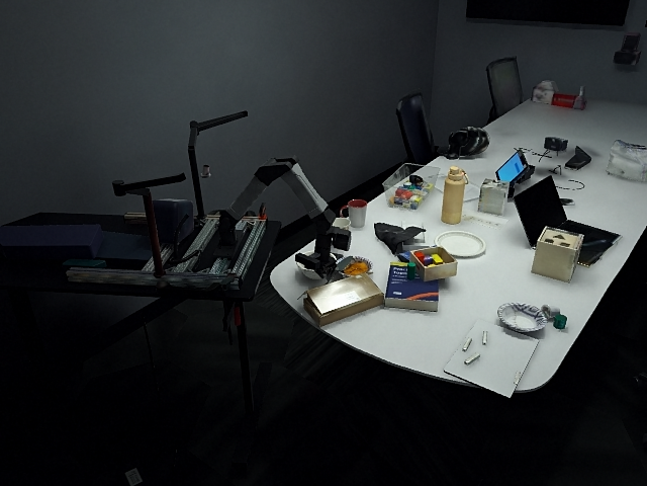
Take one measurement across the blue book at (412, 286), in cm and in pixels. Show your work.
Physical size ≈ 18.4 cm
Edges: (387, 284), (438, 289)
Apparent size = √((438 − 387)² + (289 − 284)²) = 51 px
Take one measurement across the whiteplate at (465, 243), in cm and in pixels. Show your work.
Physical size ≈ 21.5 cm
Edges: (434, 243), (486, 243)
Apparent size = 486 − 434 = 52 px
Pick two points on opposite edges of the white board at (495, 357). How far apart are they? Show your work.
Physical size ≈ 20.0 cm
Edges: (461, 343), (524, 370)
Apparent size = √((524 − 461)² + (370 − 343)²) = 69 px
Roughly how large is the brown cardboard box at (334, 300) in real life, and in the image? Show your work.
Physical size ≈ 26.7 cm
Edges: (306, 311), (377, 285)
Apparent size = √((377 − 306)² + (311 − 285)²) = 76 px
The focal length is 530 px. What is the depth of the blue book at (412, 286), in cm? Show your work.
Depth = focal length × physical size / apparent size = 530 × 18.4 / 51 = 191.2 cm
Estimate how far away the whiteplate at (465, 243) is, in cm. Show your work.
Depth = focal length × physical size / apparent size = 530 × 21.5 / 52 = 219.1 cm
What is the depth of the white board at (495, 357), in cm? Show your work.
Depth = focal length × physical size / apparent size = 530 × 20.0 / 69 = 153.6 cm
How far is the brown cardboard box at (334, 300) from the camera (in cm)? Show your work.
Depth = focal length × physical size / apparent size = 530 × 26.7 / 76 = 186.2 cm
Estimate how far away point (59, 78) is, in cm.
226.4
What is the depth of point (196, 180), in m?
2.115
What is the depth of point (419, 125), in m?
3.381
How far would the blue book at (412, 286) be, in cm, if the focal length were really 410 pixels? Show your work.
Depth = focal length × physical size / apparent size = 410 × 18.4 / 51 = 147.9 cm
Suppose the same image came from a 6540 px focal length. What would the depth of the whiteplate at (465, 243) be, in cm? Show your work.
Depth = focal length × physical size / apparent size = 6540 × 21.5 / 52 = 2704.0 cm
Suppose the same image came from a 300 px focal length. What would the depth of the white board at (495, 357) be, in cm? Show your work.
Depth = focal length × physical size / apparent size = 300 × 20.0 / 69 = 87.0 cm
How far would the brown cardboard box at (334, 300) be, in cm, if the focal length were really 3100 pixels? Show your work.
Depth = focal length × physical size / apparent size = 3100 × 26.7 / 76 = 1089.1 cm
